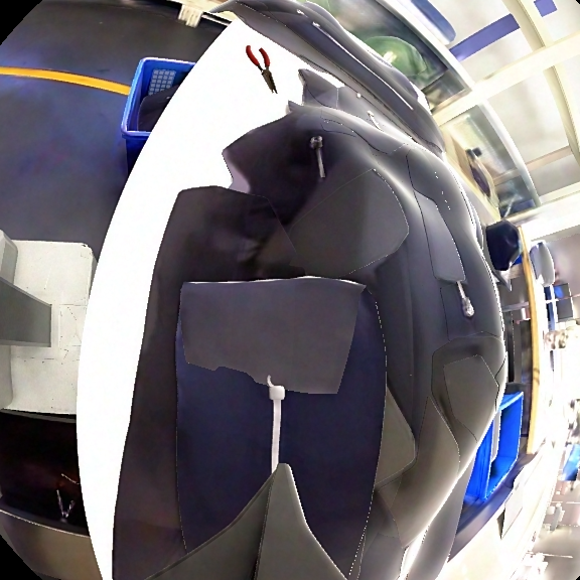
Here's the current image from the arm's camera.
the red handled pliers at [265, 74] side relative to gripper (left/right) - left
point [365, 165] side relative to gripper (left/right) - right
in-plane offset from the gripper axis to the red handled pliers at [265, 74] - left: 5.3 cm / up: 33.0 cm
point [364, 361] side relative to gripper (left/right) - right
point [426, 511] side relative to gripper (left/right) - right
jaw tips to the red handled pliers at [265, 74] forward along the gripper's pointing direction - 26.6 cm
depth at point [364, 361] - 18.4 cm
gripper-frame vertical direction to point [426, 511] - down
